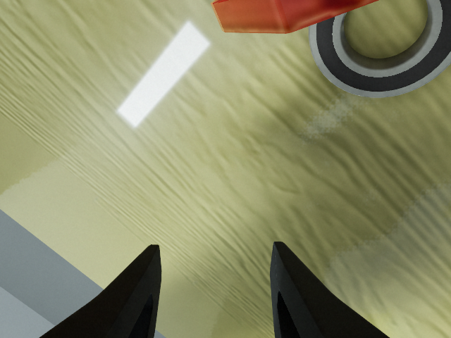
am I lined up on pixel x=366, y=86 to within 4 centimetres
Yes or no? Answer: No.
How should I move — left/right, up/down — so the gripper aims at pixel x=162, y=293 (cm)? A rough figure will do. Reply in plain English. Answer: Centering the claw on pixel x=162, y=293 means moving it 6 centimetres left and 19 centimetres down.
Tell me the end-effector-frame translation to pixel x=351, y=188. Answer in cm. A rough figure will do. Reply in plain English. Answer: The hand-frame displacement from the fingertips to pixel x=351, y=188 is 7 centimetres right, 2 centimetres down and 8 centimetres forward.
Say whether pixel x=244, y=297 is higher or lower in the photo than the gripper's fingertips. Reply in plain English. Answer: Pixel x=244, y=297 is lower in the photo.
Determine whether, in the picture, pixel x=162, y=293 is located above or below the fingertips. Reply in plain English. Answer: Pixel x=162, y=293 appears below the fingertips in the picture.
